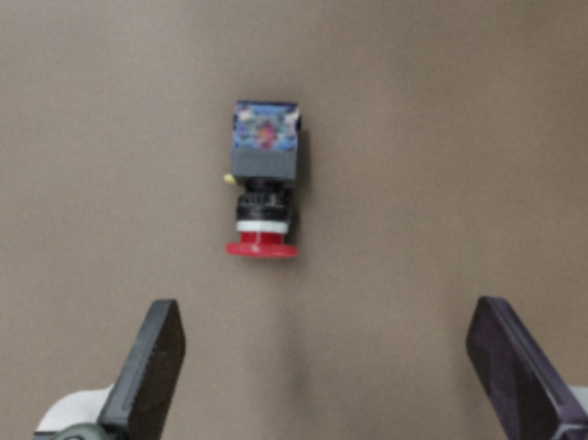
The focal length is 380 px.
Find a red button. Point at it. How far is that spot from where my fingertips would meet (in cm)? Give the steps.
Where the fingertips would meet: at (323, 291), depth ≈ 12.3 cm
Red button: at (269, 165), depth ≈ 18.8 cm
Ahead = object depth - fingertip depth = 18.8 - 12.3 = 6.5 cm
Right of the fingertips ≈ -2.1 cm
Down from the fingertips ≈ -5.0 cm
Distance = sqrt(ahead^2 + right^2 + down^2) = sqrt(6.5^2 + (-2.1)^2 + (-5.0)^2) = 8.5 cm
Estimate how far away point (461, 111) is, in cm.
22.2
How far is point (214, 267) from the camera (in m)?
0.218
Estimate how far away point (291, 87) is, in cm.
21.9
